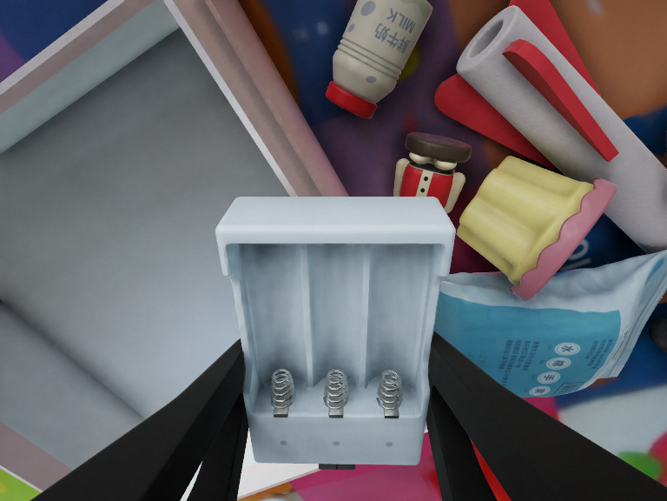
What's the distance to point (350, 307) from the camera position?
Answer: Roughly 10.0 centimetres.
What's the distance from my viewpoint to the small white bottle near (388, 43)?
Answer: Roughly 13.6 centimetres.
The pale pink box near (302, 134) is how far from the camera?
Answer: Roughly 14.7 centimetres.
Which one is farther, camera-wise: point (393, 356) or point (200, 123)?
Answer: Point (200, 123).
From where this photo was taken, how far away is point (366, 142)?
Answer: Roughly 17.8 centimetres.
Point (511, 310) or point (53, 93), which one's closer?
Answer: Point (53, 93).
